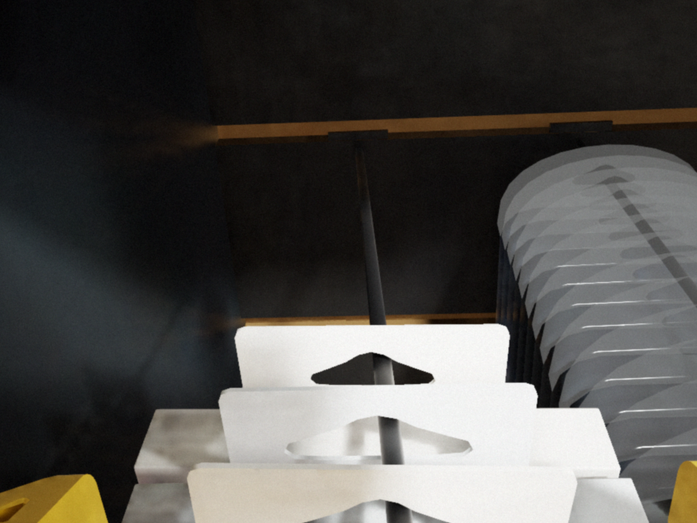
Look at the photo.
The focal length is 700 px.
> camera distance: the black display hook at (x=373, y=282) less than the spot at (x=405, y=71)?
yep
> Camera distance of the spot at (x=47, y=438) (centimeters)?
15.2 centimeters
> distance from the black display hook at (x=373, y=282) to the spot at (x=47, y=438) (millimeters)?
79 millimeters
